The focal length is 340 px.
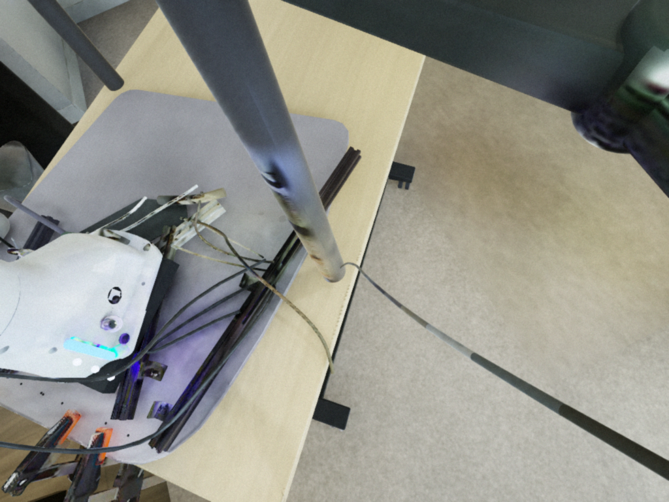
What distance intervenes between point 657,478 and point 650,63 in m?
1.369

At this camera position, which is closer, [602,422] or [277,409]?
[277,409]

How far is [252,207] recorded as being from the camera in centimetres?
57.3

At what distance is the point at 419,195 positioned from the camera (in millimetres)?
1362

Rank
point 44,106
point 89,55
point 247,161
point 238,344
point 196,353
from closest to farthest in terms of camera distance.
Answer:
point 238,344 → point 196,353 → point 247,161 → point 89,55 → point 44,106

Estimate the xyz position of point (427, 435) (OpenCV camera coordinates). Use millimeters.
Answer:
(286, 567, 1050)

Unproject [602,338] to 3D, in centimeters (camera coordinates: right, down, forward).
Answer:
(85.0, 27.8, 108.3)

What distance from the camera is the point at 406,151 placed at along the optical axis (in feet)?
4.753

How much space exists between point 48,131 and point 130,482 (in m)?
1.539

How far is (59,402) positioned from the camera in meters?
0.493

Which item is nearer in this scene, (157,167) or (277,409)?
(277,409)

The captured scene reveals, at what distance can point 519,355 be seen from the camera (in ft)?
3.603

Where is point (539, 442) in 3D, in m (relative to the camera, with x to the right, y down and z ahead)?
(0.601, 0.563, 1.004)

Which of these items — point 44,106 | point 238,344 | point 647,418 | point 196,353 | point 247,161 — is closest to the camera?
point 238,344

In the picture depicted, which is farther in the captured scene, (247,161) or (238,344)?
(247,161)

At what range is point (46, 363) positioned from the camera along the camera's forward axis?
403 mm

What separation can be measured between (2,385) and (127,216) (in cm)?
31.1

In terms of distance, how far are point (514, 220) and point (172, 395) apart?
4.054 feet

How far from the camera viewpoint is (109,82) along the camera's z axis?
727mm

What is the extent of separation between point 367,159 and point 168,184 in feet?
1.181

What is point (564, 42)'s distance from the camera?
7.4cm

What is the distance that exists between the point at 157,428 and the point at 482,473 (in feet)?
3.113

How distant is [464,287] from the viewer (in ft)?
3.943
